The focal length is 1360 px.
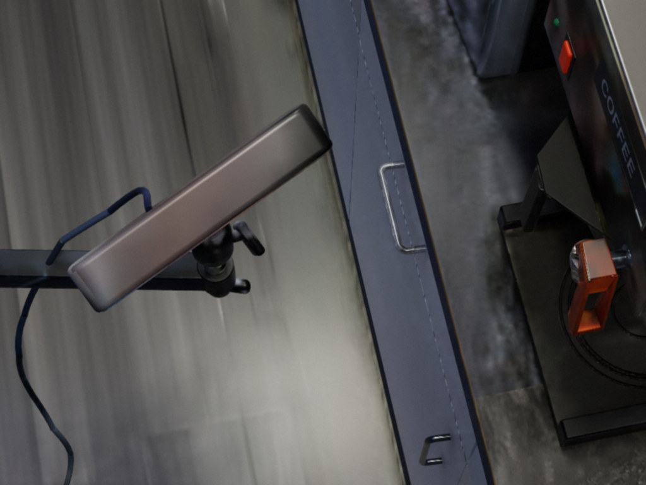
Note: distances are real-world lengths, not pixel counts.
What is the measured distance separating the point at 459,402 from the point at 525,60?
33.7cm

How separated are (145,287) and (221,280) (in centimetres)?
5.4

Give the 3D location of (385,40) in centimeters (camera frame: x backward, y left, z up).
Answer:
(-130.7, -6.0, 19.4)

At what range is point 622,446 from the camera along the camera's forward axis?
1.153m

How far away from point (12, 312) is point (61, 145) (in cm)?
29.6

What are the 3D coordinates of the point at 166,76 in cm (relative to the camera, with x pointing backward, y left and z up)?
(-228.0, 26.3, 27.7)

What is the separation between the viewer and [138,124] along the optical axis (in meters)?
2.246

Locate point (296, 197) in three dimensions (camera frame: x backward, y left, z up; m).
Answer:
(-2.193, 0.043, 0.072)

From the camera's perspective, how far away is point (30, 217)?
2183 mm

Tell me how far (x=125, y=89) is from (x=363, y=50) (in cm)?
82.4

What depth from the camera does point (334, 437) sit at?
2.040 m

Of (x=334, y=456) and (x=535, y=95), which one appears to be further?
(x=334, y=456)

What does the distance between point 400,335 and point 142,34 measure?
0.877m

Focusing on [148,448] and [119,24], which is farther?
[119,24]

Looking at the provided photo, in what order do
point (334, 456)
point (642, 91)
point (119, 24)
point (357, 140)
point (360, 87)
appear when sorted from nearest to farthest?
point (642, 91) → point (360, 87) → point (357, 140) → point (334, 456) → point (119, 24)

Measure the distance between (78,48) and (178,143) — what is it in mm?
252

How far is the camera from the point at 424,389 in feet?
5.121

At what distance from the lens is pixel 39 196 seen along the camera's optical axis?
2197 millimetres

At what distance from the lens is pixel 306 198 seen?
7.191 ft

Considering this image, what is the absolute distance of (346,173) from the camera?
1.949m

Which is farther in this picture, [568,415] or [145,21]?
[145,21]

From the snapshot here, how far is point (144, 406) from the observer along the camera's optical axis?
206.1 centimetres

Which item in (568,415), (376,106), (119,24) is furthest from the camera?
(119,24)
